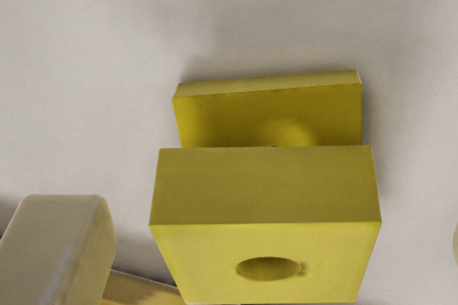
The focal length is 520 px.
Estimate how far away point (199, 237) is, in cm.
11.5
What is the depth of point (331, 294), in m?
0.15
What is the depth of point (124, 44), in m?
0.14
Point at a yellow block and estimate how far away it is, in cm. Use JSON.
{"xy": [246, 247], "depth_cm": 11.9}
